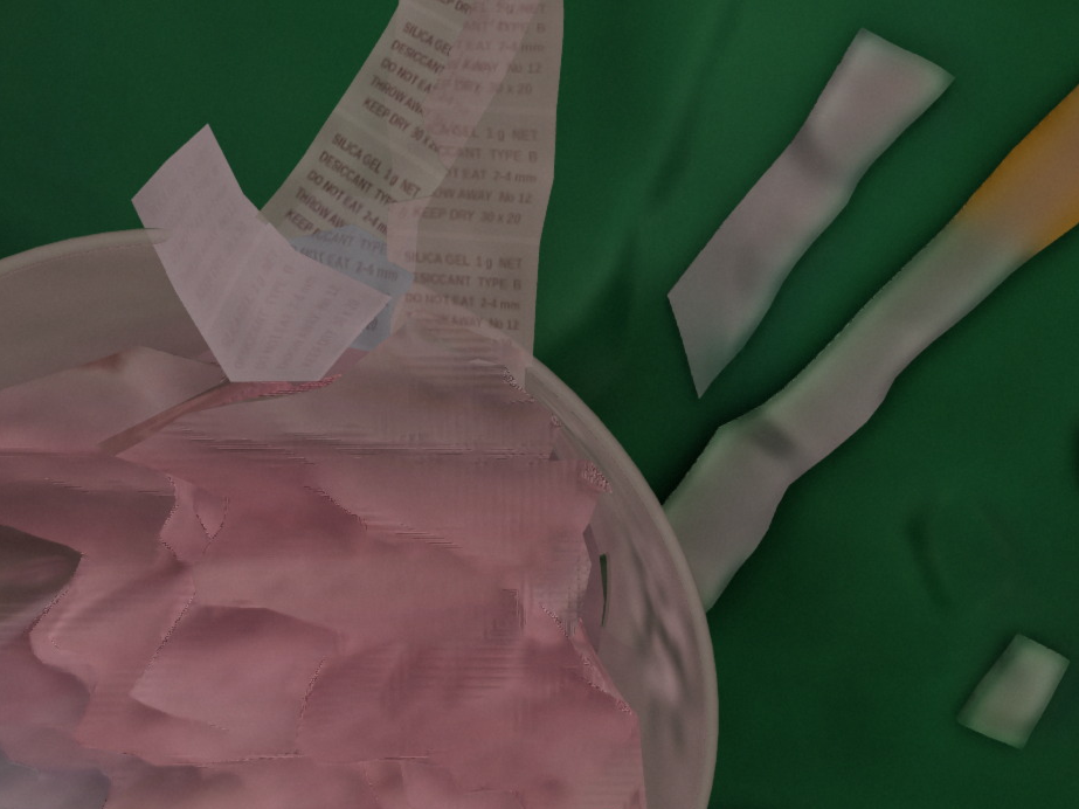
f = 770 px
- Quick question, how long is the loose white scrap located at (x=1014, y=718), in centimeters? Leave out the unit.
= 3.5
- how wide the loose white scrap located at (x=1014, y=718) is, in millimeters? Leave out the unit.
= 21
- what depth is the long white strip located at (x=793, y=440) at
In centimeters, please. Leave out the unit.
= 21.9
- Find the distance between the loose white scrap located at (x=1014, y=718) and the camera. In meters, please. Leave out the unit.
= 0.245
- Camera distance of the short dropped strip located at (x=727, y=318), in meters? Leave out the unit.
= 0.217
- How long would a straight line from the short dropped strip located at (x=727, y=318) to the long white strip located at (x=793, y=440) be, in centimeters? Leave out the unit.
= 3.9
